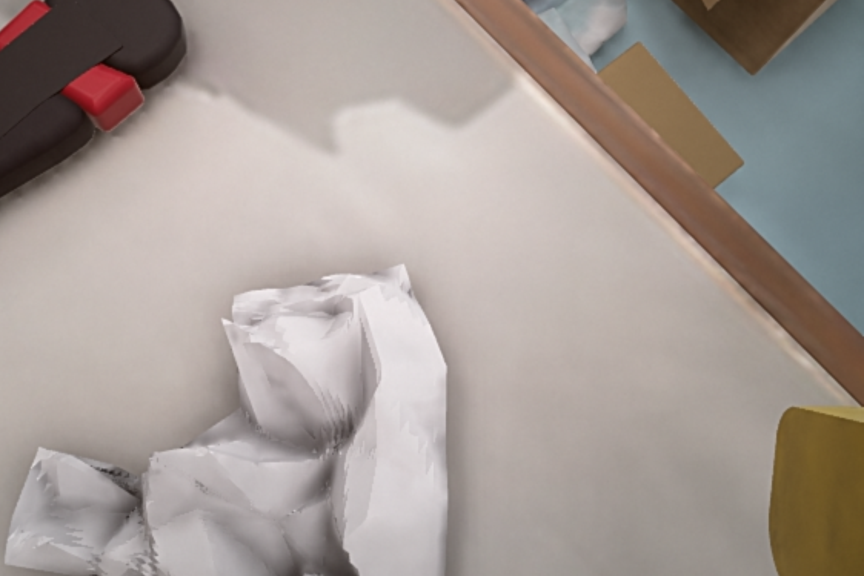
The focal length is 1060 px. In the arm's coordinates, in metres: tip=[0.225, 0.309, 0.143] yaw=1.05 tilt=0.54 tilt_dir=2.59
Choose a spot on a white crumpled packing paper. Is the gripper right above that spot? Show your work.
White crumpled packing paper: pixel (352, 541)
Where the gripper would land: (324, 481)
Gap right in the picture: about 0.007 m
Gap up in the picture: about -0.013 m
Picture right, in the arm's axes = (cos(yaw), sin(yaw)) = (cos(1.05), sin(1.05)) = (0.498, 0.867)
Picture up, in the arm's axes = (-sin(yaw), cos(yaw)) = (-0.867, 0.498)
Move = gap right * picture right + gap up * picture up = 0.007 * (0.498, 0.867) + (-0.013) * (-0.867, 0.498) = (0.015, 0.000) m
New position = tip + move = (0.225, 0.309) + (0.015, 0.000) = (0.240, 0.309) m
Length of the move = sqrt(0.015^2 + 0.000^2) = 0.015 m
Lined up (within 0.02 m)? 0.015 < 0.02, so yes
